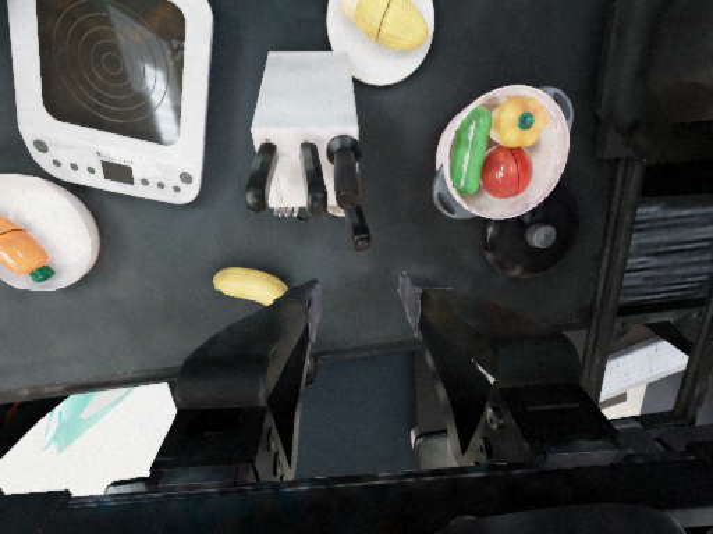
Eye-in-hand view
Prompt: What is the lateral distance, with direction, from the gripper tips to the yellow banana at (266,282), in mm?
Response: 89 mm left

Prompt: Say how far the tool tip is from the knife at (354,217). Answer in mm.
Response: about 76 mm

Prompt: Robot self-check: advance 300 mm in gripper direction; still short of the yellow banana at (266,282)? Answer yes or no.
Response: no

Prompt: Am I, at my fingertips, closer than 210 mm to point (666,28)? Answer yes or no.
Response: no

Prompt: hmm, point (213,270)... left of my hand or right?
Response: left

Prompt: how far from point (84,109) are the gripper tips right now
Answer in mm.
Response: about 306 mm

